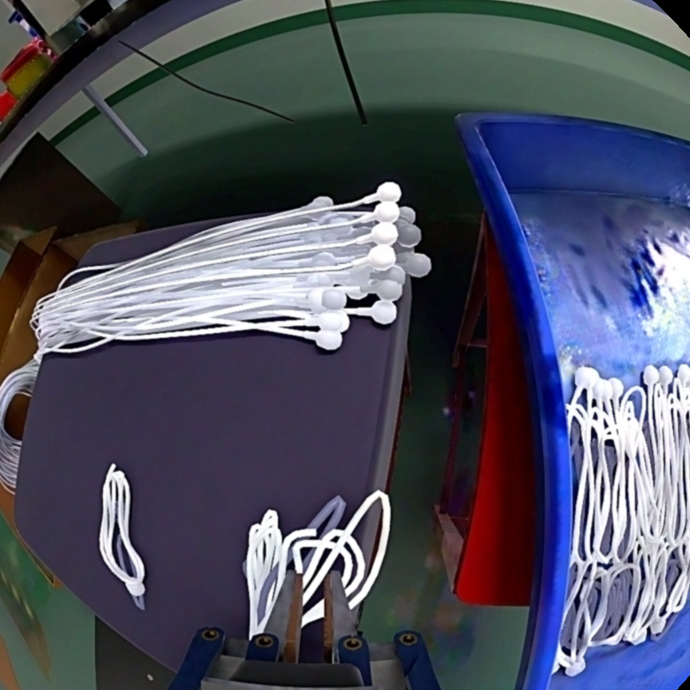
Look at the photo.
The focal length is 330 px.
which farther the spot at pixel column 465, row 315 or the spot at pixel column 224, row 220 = The spot at pixel column 465, row 315
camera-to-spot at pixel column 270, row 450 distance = 197 mm
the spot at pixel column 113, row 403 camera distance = 240 mm
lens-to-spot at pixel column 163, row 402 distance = 228 mm
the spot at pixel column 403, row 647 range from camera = 74 mm
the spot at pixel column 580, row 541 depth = 172 mm
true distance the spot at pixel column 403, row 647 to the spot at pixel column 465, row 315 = 480 mm
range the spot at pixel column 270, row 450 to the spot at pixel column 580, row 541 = 235 mm
